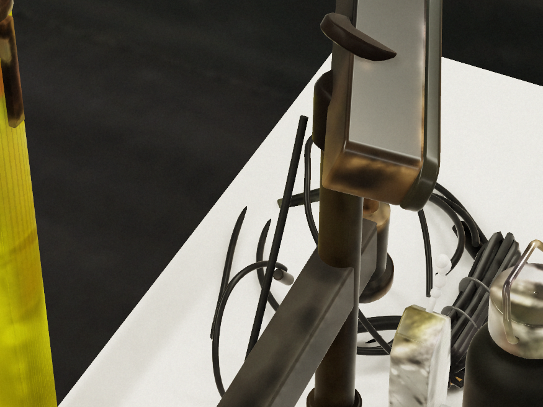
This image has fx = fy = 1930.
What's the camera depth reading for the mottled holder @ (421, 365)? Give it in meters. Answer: 1.32 m
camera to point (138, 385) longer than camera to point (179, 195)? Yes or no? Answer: no
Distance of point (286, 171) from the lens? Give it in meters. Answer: 1.62 m
